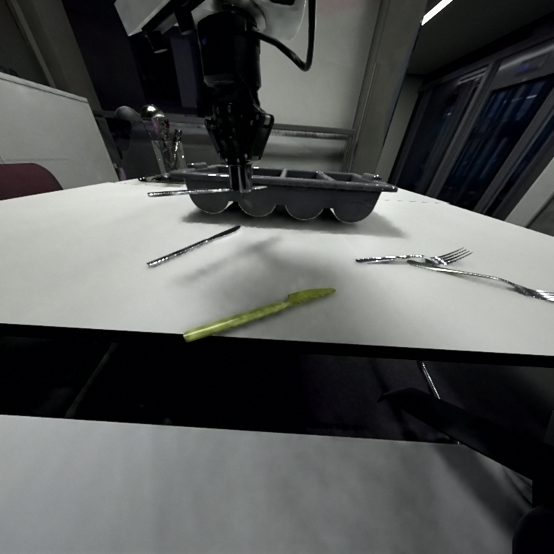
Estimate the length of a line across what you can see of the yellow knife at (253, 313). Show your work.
Actual size: about 16.9 cm
Edges: (184, 338), (325, 288)
Apparent size = sqrt((325 - 184)^2 + (338 - 288)^2) = 150 px
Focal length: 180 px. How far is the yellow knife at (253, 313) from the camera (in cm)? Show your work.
Depth = focal length * actual size / apparent size = 180 * 16.9 / 150 = 20.3 cm
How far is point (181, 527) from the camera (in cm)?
7.5
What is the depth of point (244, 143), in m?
0.264
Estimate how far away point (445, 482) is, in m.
0.089
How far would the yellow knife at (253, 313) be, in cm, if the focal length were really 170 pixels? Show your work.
Depth = focal length * actual size / apparent size = 170 * 16.9 / 150 = 19.2 cm
